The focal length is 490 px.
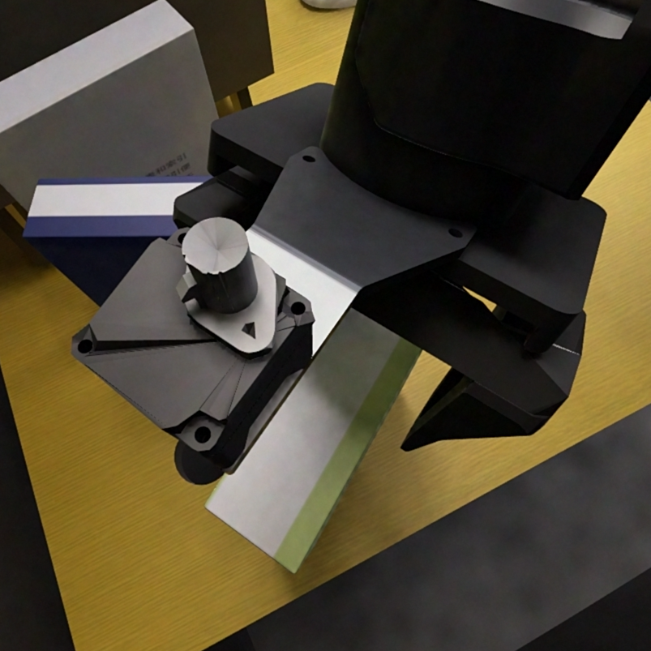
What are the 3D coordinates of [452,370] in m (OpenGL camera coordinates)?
(0.046, -0.016, -0.184)

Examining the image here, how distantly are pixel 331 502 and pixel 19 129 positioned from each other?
0.258 metres

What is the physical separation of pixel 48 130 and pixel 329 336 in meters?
0.271

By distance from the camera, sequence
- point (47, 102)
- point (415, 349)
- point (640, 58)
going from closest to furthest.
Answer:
point (640, 58)
point (415, 349)
point (47, 102)

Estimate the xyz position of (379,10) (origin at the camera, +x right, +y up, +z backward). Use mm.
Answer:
(10, 59, -90)

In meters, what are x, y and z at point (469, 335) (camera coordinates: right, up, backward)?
(0.035, -0.002, -0.123)

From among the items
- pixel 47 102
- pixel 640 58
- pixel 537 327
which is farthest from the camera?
pixel 47 102

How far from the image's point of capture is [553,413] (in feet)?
0.402

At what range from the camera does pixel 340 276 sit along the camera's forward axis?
0.300 feet

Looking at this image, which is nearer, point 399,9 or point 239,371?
point 239,371

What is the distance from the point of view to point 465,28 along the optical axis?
0.275 feet

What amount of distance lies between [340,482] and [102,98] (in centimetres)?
25.4

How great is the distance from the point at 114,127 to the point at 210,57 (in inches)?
6.11

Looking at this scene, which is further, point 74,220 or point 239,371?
point 74,220

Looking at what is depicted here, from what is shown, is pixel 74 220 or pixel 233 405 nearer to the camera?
pixel 233 405

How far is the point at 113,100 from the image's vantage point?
28.4 cm

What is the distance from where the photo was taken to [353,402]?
7.79 inches

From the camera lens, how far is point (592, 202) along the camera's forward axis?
0.495ft

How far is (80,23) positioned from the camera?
32.6 cm

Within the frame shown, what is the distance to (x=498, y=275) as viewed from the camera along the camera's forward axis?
0.363 ft

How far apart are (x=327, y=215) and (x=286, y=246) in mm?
16

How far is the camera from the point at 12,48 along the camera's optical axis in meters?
0.313

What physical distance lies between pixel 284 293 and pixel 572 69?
0.212 ft
